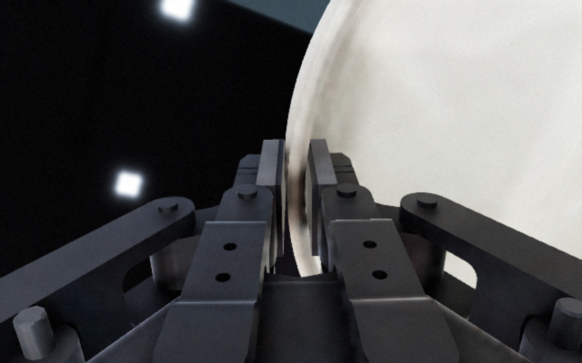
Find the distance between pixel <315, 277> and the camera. Approximately 89 millimetres
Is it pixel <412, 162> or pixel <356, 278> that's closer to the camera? Pixel <356, 278>
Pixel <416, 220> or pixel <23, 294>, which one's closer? Pixel <23, 294>
